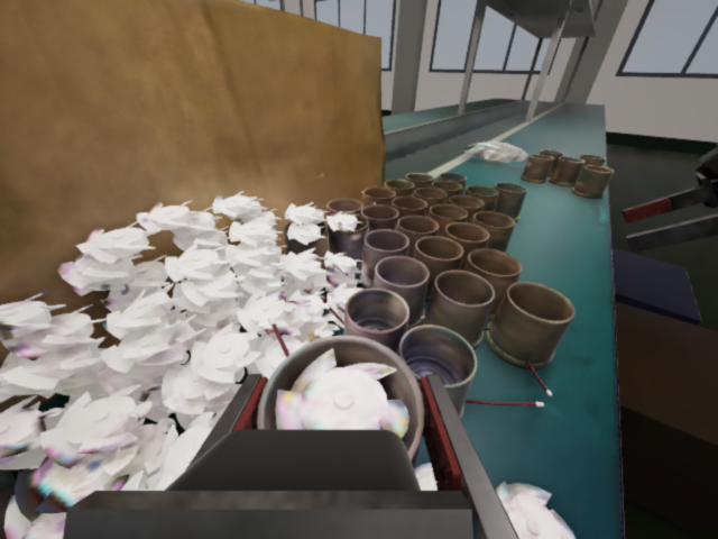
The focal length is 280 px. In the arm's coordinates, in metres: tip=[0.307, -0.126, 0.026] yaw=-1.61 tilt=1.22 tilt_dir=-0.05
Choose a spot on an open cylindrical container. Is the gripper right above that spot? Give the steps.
Open cylindrical container: at (530, 337)
Where the gripper would land: (344, 399)
Gap right in the picture ≈ 0.163 m
Gap up in the picture ≈ 0.108 m
Picture right, in the arm's axes = (cos(yaw), sin(yaw)) = (cos(-1.61), sin(-1.61)) = (-0.039, -0.999)
Picture up, in the arm's axes = (-sin(yaw), cos(yaw)) = (0.999, -0.039)
Move = gap right × picture right + gap up × picture up = 0.163 × (-0.039, -0.999) + 0.108 × (0.999, -0.039) = (0.102, -0.167) m
Goal = tip + move = (0.307, -0.126) + (0.102, -0.167) = (0.409, -0.293) m
Distance to move = √(0.102² + (-0.167)²) = 0.196 m
Lined up (within 0.02 m)? 0.196 ≥ 0.02, so no
